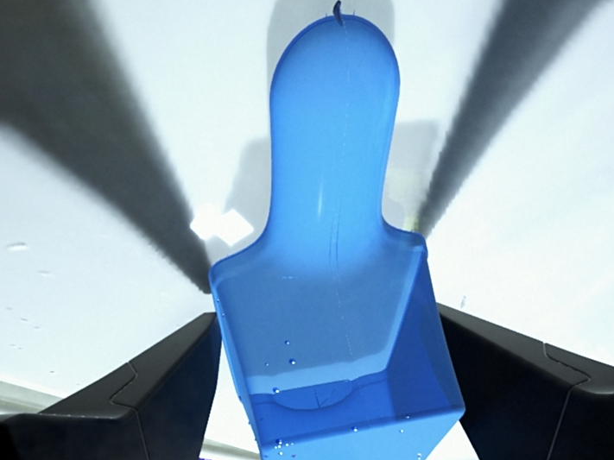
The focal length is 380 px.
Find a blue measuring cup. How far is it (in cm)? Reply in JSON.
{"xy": [310, 411], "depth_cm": 7.9}
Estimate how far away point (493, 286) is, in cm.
14.0
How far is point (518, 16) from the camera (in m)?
0.075
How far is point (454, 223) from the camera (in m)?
0.113
